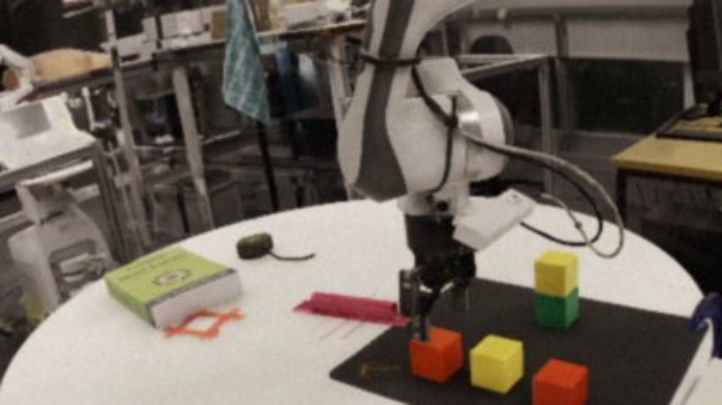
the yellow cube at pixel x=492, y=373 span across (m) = 0.07
